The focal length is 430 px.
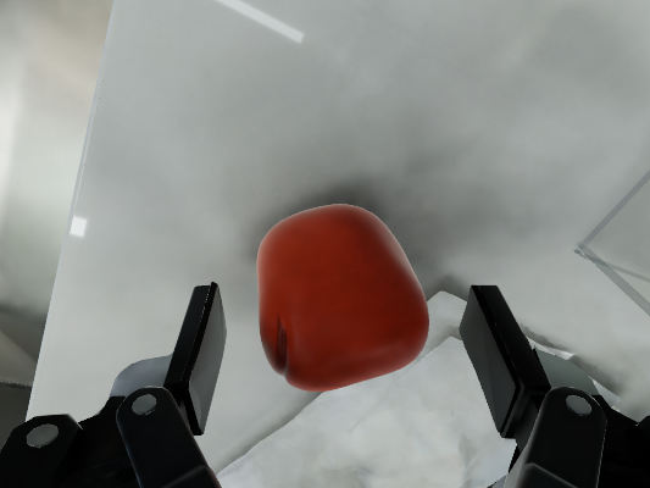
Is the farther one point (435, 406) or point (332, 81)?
point (435, 406)

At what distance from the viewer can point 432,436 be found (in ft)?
0.717

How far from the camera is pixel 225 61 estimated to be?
0.110m

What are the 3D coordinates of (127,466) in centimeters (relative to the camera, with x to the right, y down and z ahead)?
(-4.2, 4.7, 8.9)

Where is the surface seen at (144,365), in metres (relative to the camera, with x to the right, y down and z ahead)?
(-0.044, 0.030, 0.105)

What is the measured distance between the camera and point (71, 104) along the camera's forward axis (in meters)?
0.265

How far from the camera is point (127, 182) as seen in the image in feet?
0.411

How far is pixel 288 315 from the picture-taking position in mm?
106

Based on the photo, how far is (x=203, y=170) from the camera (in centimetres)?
12.7

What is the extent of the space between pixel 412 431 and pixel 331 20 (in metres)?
0.187

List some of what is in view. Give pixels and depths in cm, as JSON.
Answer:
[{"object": "red rounded toy", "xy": [368, 309], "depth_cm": 10.3}]

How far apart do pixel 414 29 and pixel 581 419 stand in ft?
0.326

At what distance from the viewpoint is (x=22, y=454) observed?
0.081m

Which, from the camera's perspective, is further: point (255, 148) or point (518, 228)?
point (518, 228)

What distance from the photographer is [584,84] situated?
131 millimetres

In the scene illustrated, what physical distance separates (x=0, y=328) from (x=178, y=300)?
31.3cm

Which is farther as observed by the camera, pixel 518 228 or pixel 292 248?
pixel 518 228

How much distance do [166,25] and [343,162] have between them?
6.0 cm
